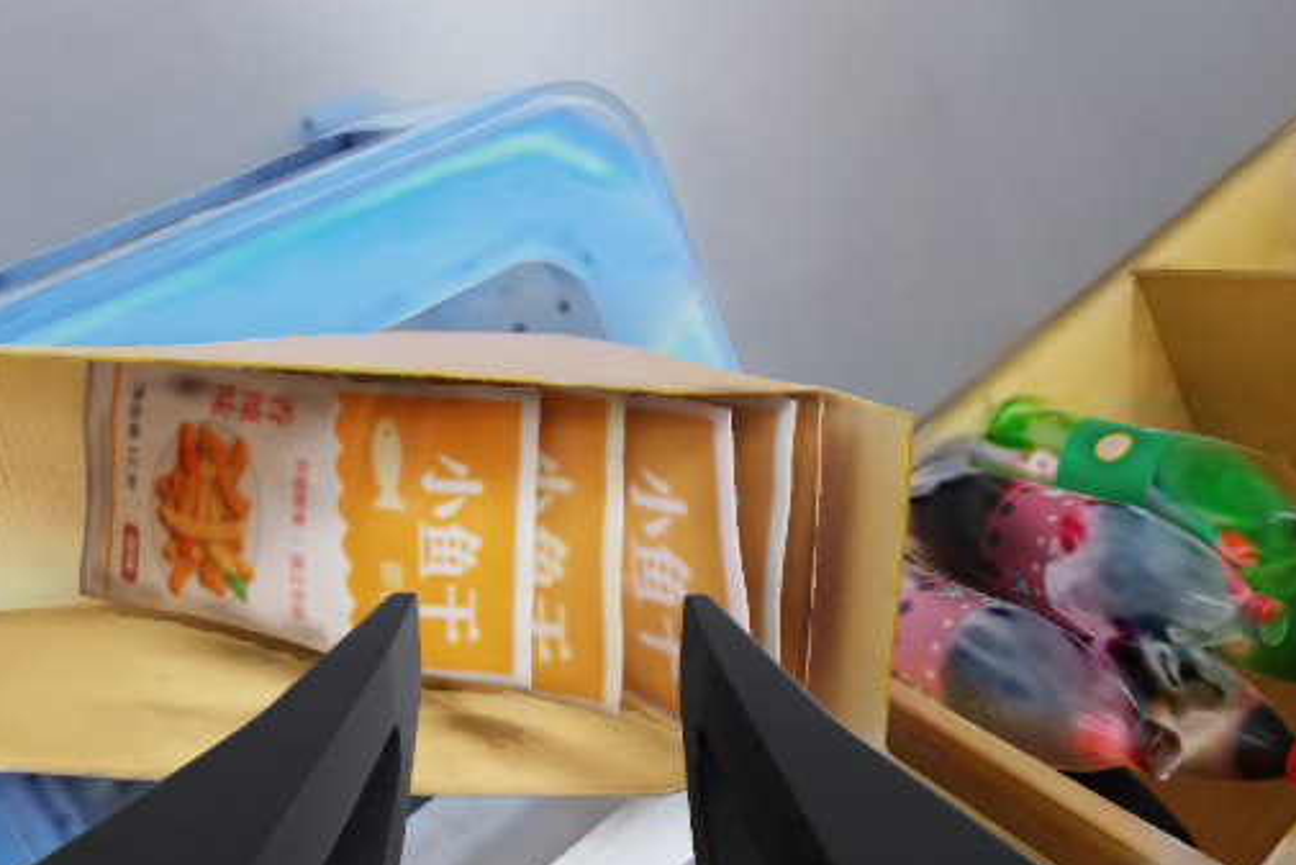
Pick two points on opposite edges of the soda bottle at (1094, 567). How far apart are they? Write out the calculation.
Real span ≈ 10.0 cm
Edges: (1079, 630), (1112, 500)
Apparent span = sqrt((1112 - 1079)^2 + (630 - 500)^2) = 134 px
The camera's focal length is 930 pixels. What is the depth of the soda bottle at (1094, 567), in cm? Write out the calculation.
Distance from the camera = focal length * real span / apparent span = 930 * 10.0 / 134 = 69.4 cm
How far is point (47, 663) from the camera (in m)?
0.20
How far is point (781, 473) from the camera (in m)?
0.17
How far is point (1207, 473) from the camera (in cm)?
71.8
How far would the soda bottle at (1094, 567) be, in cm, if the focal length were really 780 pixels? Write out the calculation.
Distance from the camera = focal length * real span / apparent span = 780 * 10.0 / 134 = 58.2 cm
